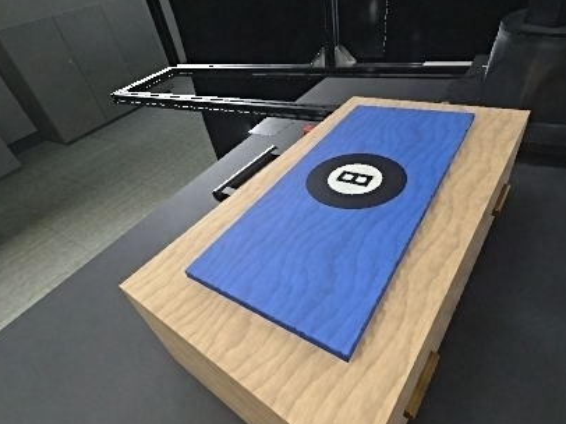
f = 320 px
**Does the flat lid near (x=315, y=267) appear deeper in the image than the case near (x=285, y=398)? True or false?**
true

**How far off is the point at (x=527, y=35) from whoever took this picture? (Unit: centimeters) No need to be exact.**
The camera is 30 centimetres from the point at (x=527, y=35).

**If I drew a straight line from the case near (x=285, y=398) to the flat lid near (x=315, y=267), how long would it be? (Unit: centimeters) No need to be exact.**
I get 5 centimetres.

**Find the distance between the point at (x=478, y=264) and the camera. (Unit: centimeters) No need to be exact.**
23 centimetres, roughly.

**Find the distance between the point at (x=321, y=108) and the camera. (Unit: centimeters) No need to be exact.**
The point at (x=321, y=108) sits about 44 centimetres away.

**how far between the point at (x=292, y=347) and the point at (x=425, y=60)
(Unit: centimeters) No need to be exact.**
It's about 55 centimetres.

